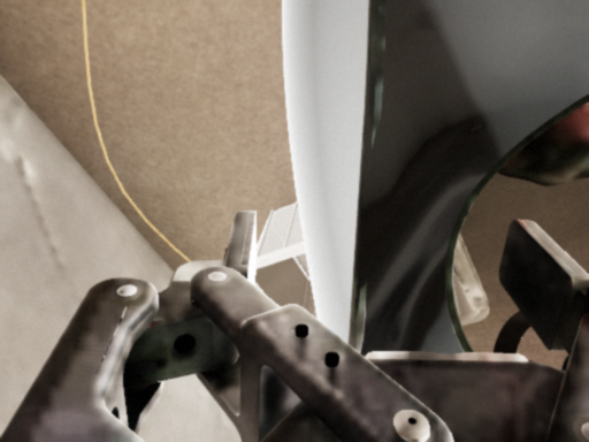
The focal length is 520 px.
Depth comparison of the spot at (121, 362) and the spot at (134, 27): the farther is the spot at (134, 27).
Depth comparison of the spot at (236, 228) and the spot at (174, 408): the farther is the spot at (174, 408).
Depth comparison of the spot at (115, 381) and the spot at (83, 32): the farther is the spot at (83, 32).
